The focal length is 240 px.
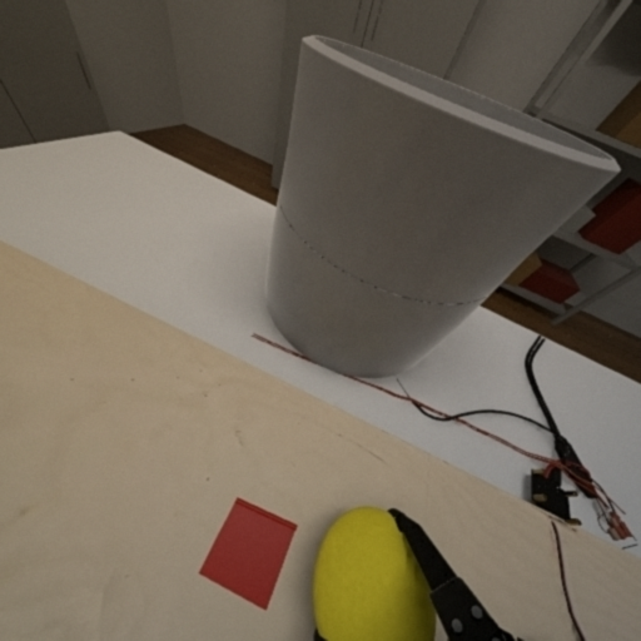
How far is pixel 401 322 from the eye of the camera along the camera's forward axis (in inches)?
7.97

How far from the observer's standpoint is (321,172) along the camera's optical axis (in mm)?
158

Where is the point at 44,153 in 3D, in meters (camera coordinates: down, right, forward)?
(-0.274, -0.452, 0.394)

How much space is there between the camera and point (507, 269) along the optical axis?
18.1 cm

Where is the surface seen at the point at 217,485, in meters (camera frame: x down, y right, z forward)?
(0.125, -0.078, 0.183)

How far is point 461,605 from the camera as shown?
4.10 inches

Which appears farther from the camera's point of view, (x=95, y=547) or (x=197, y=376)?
(x=197, y=376)

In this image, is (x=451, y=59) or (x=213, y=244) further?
(x=451, y=59)

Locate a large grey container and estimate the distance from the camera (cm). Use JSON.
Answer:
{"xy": [398, 169], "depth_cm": 12.9}

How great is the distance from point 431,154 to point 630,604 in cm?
38.9

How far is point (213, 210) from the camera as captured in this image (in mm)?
412

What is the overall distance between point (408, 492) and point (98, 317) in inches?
13.26

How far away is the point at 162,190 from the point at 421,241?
45.6cm

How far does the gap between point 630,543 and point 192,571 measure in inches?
16.18

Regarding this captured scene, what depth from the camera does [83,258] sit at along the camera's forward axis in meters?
0.290

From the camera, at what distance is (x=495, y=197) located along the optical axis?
0.127 metres

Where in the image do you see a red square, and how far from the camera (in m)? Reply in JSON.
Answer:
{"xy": [243, 564], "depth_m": 0.161}

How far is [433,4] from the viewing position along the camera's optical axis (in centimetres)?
105.5
